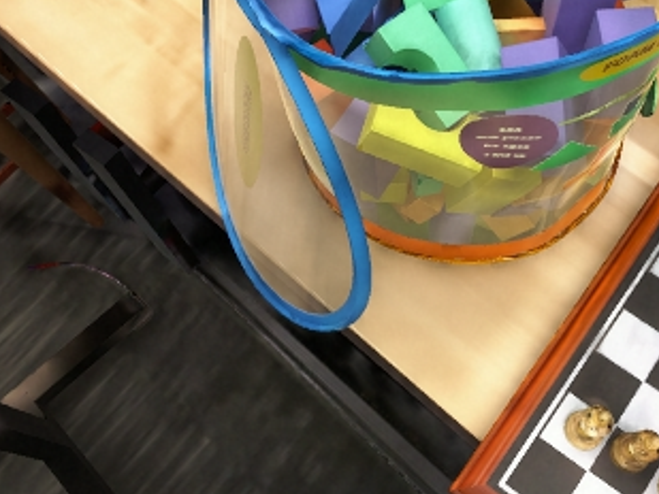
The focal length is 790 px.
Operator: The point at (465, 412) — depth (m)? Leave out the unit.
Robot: 0.597
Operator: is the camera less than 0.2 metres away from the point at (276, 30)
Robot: no
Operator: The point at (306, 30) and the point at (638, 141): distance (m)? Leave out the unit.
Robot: 0.332
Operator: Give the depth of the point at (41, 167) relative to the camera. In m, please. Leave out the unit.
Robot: 1.519
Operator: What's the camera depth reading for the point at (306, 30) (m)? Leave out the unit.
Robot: 0.500
